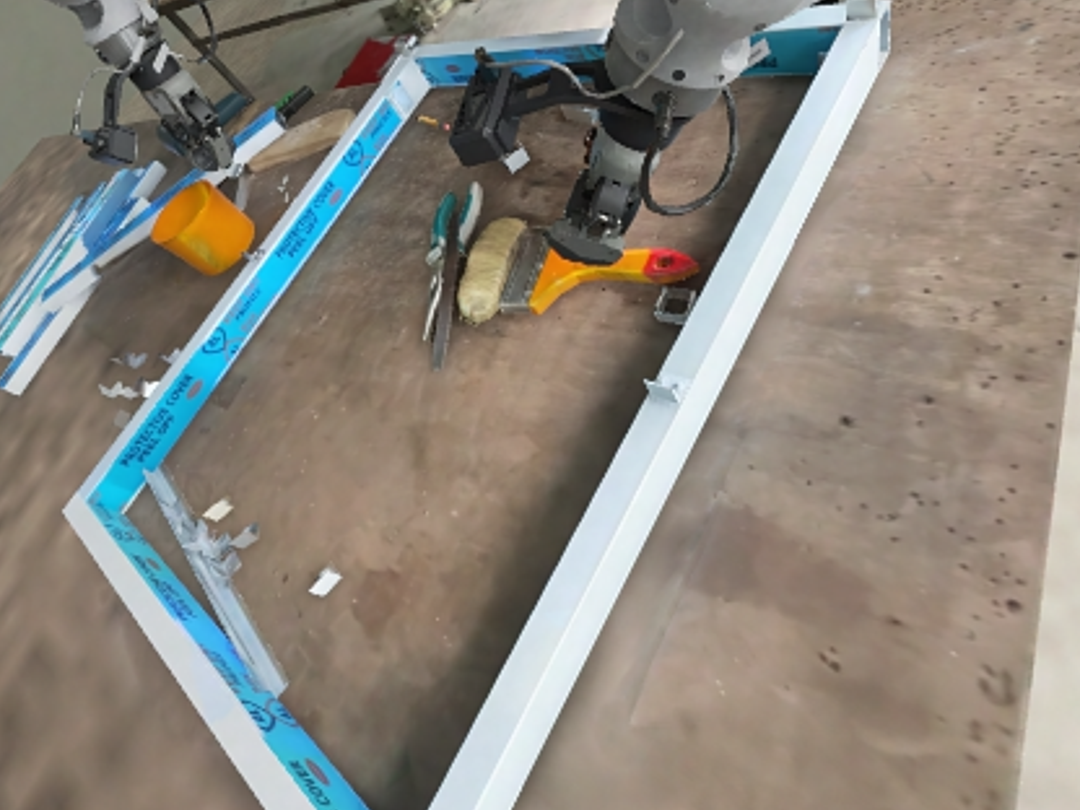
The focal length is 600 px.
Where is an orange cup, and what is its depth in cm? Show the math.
Position in the image: (203, 232)
Edge pixels: (180, 256), (230, 200)
Apparent size = sqrt((230 - 180)^2 + (256 - 200)^2) = 75 px
Actual size ≈ 10.9 cm
Depth = focal length * actual size / apparent size = 600 * 10.9 / 75 = 87.2 cm
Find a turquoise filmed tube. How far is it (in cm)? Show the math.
Position in the image: (29, 318)
Edge pixels: (2, 354), (129, 170)
Apparent size = sqrt((129 - 2)^2 + (354 - 170)^2) = 224 px
Actual size ≈ 42.1 cm
Depth = focal length * actual size / apparent size = 600 * 42.1 / 224 = 112.8 cm
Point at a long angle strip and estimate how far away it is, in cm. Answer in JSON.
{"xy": [245, 639], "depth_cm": 54.9}
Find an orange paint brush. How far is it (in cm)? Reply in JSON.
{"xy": [536, 281], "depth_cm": 57.2}
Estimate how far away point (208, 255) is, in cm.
88.3
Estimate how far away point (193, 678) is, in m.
0.487
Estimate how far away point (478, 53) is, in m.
0.397
